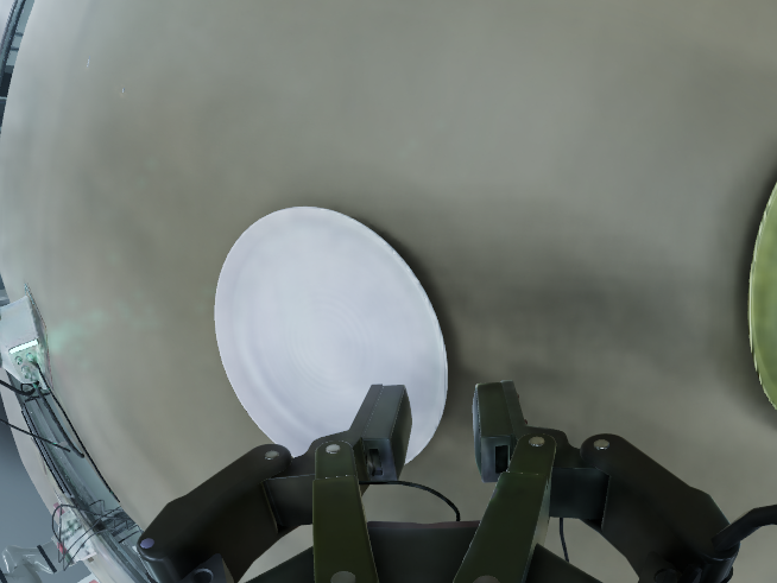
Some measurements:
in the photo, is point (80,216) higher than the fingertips yes
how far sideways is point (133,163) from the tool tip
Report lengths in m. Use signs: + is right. -0.334
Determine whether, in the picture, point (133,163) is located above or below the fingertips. above
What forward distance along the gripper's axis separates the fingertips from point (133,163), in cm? 16.2
